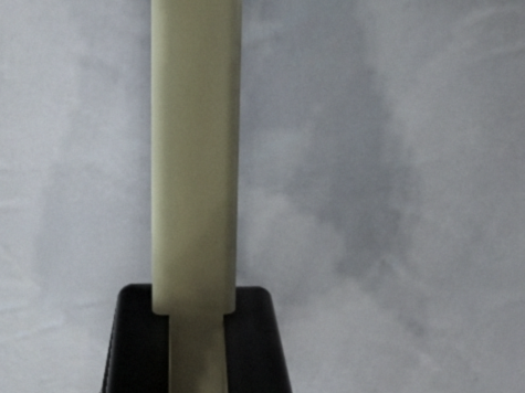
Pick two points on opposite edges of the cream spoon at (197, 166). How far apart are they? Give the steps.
Real span ≈ 1.0 cm
Endpoints: (151, 166), (238, 166)
Span in the image = 238 − 151 = 87 px
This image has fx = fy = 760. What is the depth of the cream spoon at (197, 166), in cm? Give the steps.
Distance from the camera = focal length × real span / span in the image = 760 × 1.0 / 87 = 8.7 cm
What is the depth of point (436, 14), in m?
0.111
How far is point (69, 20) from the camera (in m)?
0.110
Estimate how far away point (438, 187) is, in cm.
12.3
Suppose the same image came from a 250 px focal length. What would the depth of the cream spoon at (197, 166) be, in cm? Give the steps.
Distance from the camera = focal length × real span / span in the image = 250 × 1.0 / 87 = 2.9 cm
